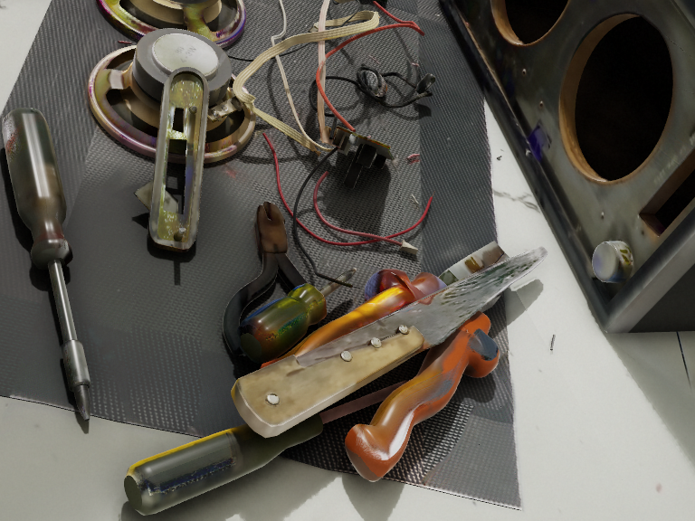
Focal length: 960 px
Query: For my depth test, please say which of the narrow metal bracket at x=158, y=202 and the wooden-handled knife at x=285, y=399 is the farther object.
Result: the narrow metal bracket
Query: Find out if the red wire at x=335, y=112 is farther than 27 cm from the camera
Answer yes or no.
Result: yes
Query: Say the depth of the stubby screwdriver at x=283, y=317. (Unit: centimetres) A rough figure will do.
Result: about 42 cm
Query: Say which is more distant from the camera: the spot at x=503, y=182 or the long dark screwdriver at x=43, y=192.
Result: the spot at x=503, y=182
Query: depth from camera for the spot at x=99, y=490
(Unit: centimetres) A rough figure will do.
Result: about 37 cm
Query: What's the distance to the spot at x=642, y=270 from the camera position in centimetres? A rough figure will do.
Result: about 49 cm
